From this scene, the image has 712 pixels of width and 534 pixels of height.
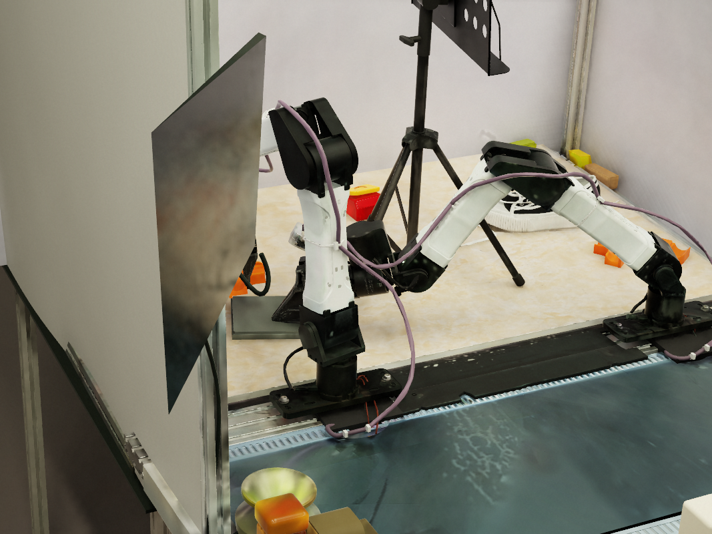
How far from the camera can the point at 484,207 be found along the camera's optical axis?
2.510 metres

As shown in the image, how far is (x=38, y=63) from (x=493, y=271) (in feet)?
3.012

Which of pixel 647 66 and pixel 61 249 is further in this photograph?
pixel 647 66

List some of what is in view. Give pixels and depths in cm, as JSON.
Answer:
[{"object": "black folding stand", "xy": [416, 139], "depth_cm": 268.9}]

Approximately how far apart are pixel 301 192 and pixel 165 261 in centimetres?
84.9

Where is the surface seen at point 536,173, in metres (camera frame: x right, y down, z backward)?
(0.277, -0.142, -2.401)

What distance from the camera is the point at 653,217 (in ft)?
10.350

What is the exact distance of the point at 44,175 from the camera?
2527 mm

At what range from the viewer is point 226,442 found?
201.1 cm

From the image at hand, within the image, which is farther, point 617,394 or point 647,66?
point 647,66

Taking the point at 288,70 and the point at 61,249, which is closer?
the point at 61,249

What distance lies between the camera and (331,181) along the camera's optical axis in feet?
7.642

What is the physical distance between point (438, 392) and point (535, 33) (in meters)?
1.076

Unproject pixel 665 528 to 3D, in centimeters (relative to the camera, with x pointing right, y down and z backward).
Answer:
(42.8, 36.2, -217.0)

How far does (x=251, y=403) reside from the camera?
2.449m

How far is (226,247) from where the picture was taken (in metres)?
1.668

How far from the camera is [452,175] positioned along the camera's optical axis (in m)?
2.727

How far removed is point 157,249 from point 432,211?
1099mm
